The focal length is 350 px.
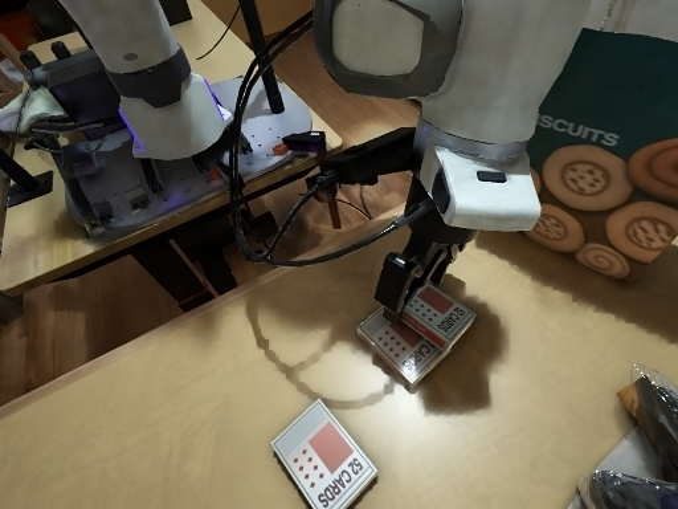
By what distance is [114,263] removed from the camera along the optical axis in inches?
65.17

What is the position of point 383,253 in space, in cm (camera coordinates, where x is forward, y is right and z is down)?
(50.8, 6.4, -0.1)

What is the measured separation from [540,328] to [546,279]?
0.072m

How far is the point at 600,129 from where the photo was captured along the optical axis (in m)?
0.337

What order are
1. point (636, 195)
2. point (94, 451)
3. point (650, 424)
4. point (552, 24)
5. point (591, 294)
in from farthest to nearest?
point (591, 294), point (94, 451), point (636, 195), point (650, 424), point (552, 24)

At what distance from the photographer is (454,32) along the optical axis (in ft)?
0.715

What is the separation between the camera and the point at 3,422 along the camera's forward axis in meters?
0.429

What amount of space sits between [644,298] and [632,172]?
0.165 m

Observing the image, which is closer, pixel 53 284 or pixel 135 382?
pixel 135 382

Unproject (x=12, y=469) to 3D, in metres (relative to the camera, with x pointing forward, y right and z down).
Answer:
(0.393, -0.366, 0.241)

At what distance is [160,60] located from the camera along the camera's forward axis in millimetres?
505

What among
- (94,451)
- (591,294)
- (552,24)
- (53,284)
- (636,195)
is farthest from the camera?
(53,284)

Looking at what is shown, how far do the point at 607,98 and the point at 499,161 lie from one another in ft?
0.499

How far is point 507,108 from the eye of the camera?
0.775 ft

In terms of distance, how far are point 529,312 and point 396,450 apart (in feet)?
0.741

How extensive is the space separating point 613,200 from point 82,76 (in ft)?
2.934

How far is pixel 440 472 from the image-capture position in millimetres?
339

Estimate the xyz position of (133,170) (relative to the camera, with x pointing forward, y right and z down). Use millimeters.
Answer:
(669, -393, -161)

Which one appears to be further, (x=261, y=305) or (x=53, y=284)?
(x=53, y=284)

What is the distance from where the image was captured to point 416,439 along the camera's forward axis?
359mm

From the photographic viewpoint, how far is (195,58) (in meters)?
0.986

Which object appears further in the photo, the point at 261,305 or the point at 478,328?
the point at 261,305

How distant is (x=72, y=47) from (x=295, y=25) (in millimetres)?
1297
